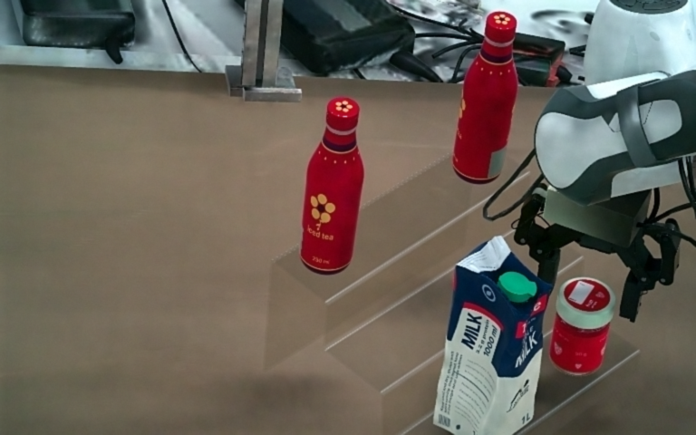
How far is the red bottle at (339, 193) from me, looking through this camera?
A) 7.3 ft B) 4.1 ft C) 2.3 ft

A

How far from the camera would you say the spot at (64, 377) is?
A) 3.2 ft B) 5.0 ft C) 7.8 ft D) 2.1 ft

C

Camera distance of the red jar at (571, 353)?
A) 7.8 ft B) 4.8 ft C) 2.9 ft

A

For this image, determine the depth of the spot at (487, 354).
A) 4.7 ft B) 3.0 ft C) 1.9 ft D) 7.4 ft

D

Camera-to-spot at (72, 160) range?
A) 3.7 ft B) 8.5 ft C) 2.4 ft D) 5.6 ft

B

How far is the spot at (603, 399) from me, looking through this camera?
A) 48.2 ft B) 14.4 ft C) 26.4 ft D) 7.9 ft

D

